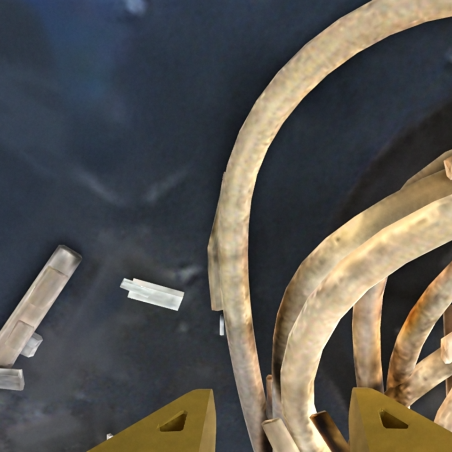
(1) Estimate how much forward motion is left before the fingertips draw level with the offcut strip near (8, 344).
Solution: 48 millimetres
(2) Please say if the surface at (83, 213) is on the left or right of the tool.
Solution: left
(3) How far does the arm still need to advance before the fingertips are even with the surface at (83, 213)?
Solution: 62 millimetres
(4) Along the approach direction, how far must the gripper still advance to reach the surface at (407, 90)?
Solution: 67 millimetres
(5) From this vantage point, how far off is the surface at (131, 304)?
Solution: 171 millimetres
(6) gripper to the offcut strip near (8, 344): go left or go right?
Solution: left
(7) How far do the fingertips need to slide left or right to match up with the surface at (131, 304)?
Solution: left by 51 millimetres
